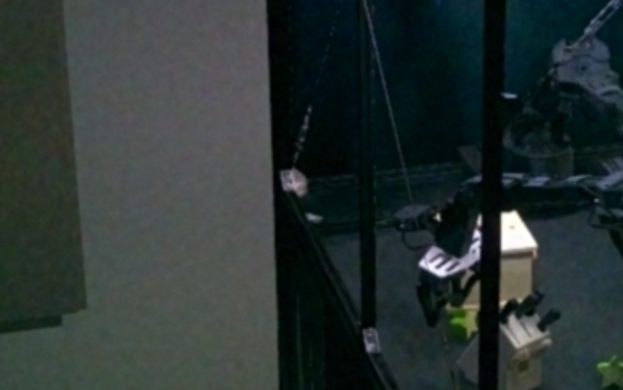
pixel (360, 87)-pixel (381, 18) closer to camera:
Pixel (360, 87)
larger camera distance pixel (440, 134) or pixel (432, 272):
Pixel (440, 134)
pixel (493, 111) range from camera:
2.29 meters
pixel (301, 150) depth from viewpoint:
3.48 meters
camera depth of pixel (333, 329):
3.78 meters
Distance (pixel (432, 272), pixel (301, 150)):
0.65 meters
